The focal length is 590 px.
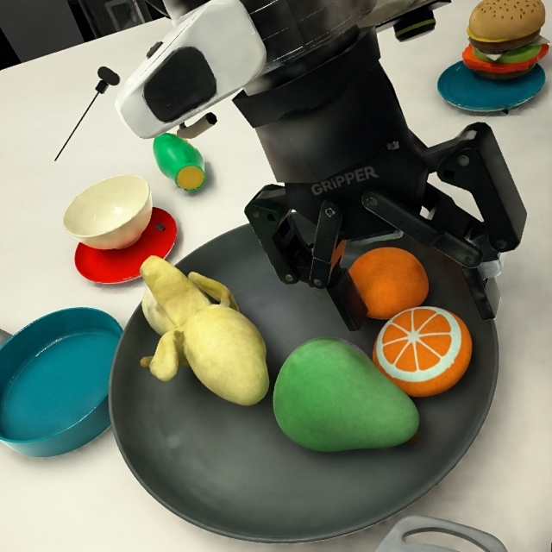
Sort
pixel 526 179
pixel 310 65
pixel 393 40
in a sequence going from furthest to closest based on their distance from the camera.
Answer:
pixel 393 40 > pixel 526 179 > pixel 310 65

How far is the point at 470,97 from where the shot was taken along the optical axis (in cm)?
57.5

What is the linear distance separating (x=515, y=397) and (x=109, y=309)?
0.315 meters

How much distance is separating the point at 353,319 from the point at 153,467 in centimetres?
15.3

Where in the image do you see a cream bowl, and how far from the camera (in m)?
[122, 204], 0.551 m

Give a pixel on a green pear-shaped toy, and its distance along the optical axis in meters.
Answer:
(307, 397), 0.323 meters

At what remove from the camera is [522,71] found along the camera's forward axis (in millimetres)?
570

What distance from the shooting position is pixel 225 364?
35.3cm

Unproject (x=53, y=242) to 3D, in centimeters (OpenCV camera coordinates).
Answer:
(-21.3, -3.2, 56.6)

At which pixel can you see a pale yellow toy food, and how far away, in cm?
[185, 315], 38.5 cm

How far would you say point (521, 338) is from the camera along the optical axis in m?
0.389

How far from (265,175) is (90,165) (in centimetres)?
20.9

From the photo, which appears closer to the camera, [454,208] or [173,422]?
[454,208]

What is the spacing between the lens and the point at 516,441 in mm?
345

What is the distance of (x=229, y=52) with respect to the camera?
0.793ft

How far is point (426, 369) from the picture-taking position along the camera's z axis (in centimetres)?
34.4

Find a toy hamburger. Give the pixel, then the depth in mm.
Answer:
[508, 56], 558 mm

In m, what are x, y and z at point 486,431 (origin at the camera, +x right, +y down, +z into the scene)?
(0.125, 0.093, 0.352)

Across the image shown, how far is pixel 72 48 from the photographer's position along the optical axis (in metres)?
0.872

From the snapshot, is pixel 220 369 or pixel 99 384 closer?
pixel 220 369

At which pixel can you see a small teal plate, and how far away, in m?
(450, 84), 0.597 m

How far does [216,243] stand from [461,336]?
0.203m
